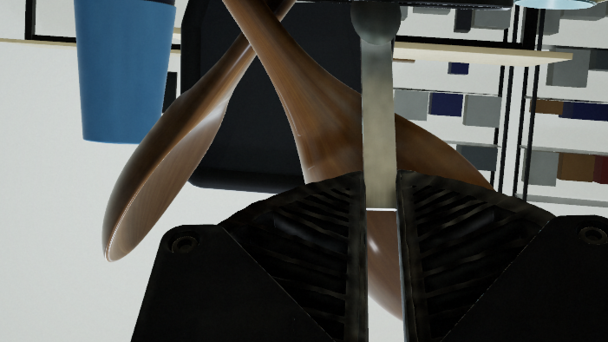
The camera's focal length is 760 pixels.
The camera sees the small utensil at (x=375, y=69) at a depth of 8.4in.
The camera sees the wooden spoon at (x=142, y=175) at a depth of 10.1in.
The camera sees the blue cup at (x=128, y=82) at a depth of 21.2in.
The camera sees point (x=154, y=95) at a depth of 21.8in.
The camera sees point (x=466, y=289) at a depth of 5.9in.
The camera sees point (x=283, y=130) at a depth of 41.5in.
